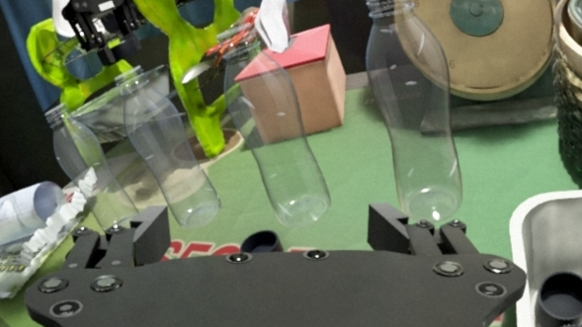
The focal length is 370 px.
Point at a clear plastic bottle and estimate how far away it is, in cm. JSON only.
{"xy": [159, 131], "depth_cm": 39.1}
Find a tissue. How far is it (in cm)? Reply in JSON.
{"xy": [268, 22], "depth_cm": 59.6}
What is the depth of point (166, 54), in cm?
117.7
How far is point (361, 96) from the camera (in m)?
0.635
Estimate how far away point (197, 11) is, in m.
0.845
